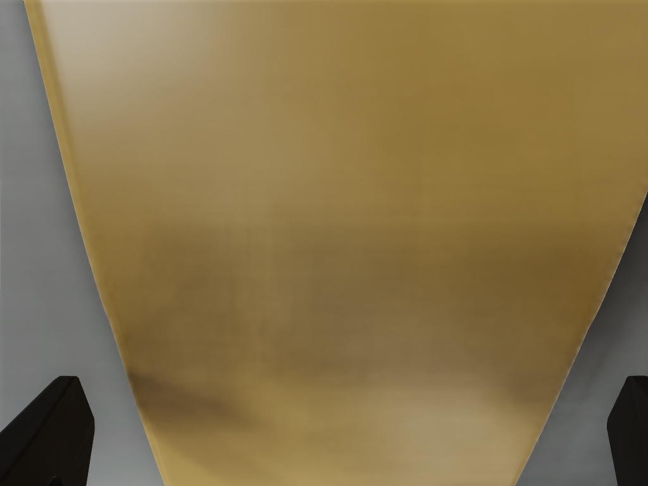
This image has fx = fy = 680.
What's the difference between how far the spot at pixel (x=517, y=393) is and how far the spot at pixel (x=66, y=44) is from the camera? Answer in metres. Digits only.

0.043

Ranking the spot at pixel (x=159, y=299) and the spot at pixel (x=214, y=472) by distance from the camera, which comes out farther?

spot at pixel (x=214, y=472)

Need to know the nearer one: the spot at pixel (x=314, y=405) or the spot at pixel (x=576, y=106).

spot at pixel (x=576, y=106)

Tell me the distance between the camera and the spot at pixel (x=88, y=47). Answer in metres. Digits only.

0.076

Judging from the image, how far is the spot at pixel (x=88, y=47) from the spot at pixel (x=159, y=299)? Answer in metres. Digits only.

0.041

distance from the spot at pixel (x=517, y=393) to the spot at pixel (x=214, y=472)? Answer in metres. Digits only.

0.063

